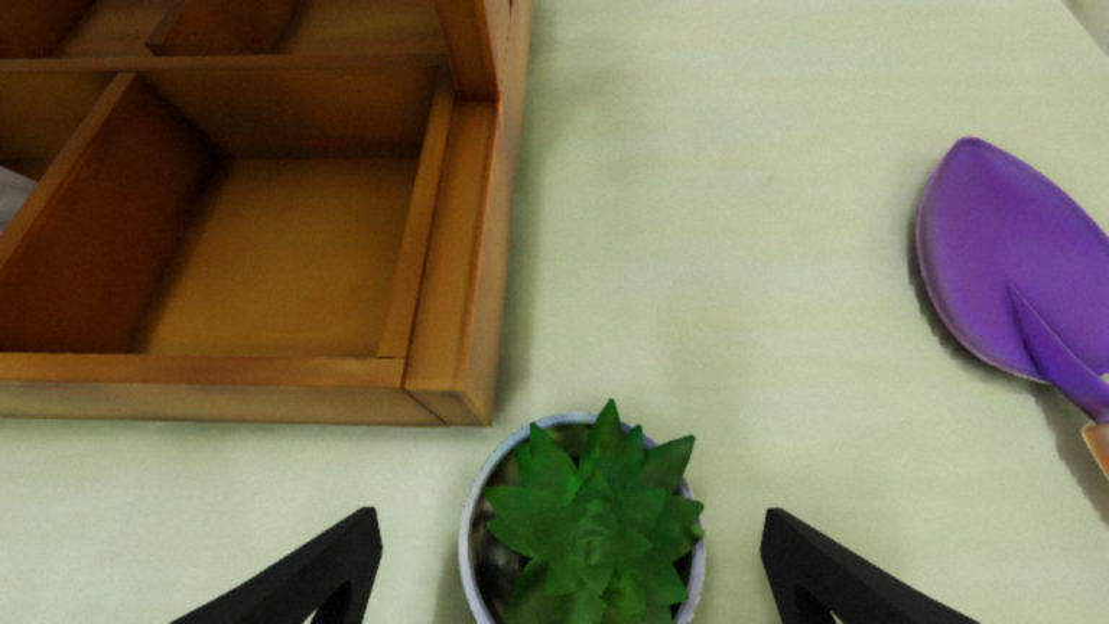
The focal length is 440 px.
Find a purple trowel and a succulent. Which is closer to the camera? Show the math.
Purple trowel: pixel (995, 288), depth ≈ 16.8 cm
Succulent: pixel (620, 512), depth ≈ 9.3 cm
Compare the depths: 9.3 < 16.8
Closer to the camera: succulent
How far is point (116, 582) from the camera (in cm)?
13.4
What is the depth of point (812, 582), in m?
0.082
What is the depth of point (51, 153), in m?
0.206
